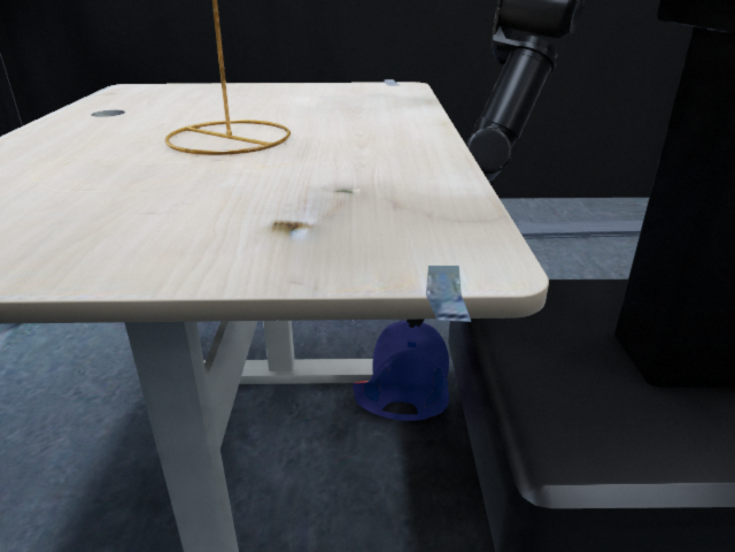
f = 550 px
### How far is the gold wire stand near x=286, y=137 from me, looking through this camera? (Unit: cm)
69.4 cm.

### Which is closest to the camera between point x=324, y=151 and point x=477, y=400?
Point x=324, y=151.

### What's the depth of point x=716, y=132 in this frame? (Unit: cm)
67.8 cm.

